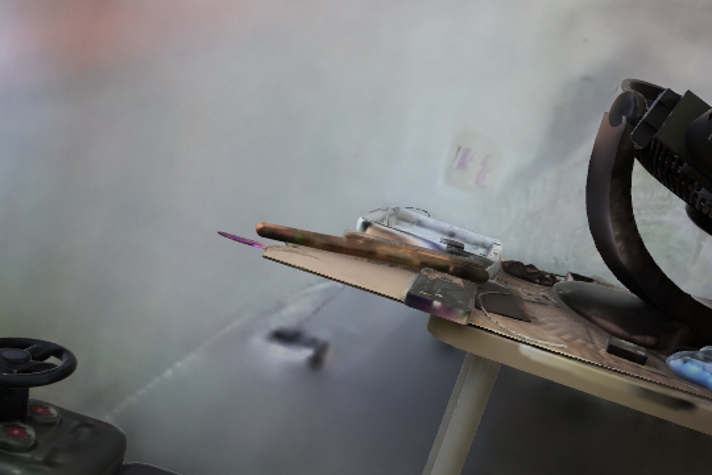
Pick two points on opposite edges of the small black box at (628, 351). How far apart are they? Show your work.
Real size ≈ 5.5 cm
Endpoints: (605, 343), (647, 358)
Size in the image = sqrt((647 - 605)^2 + (358 - 343)^2) = 45 px
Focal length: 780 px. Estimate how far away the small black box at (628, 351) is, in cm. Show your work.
Depth = focal length * real size / size in the image = 780 * 5.5 / 45 = 95.3 cm
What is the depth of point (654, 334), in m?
1.01
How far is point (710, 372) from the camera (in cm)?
90.7
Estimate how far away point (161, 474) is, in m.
1.43
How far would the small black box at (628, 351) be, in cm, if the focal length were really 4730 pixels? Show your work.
Depth = focal length * real size / size in the image = 4730 * 5.5 / 45 = 578.1 cm
